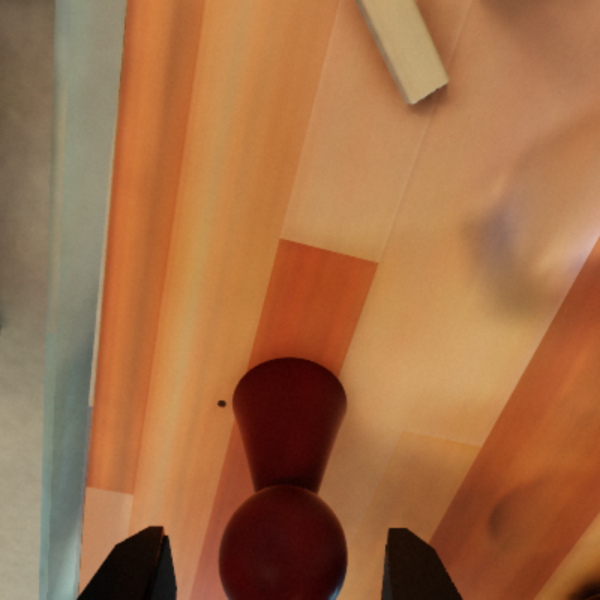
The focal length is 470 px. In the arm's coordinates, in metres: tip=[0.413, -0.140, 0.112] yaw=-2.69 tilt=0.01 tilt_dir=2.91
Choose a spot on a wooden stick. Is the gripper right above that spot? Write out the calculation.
Wooden stick: at (398, 29)
Spot straight below the gripper: (285, 409)
Gap right in the picture ~ 0.029 m
Gap up in the picture ~ 0.114 m
Picture right, in the arm's axes = (cos(yaw), sin(yaw)) = (cos(-2.69), sin(-2.69)) = (-0.900, -0.436)
Picture up, in the arm's axes = (-sin(yaw), cos(yaw)) = (0.436, -0.900)
Move = gap right * picture right + gap up * picture up = 0.029 * (-0.900, -0.436) + 0.114 * (0.436, -0.900) = (0.024, -0.115) m
Target = tip + move = (0.413, -0.140) + (0.024, -0.115) = (0.437, -0.255) m
Length of the move = sqrt(0.024**2 + (-0.115)**2) = 0.117 m
Lined up (within 0.02 m)? 0.117 >= 0.02, so no
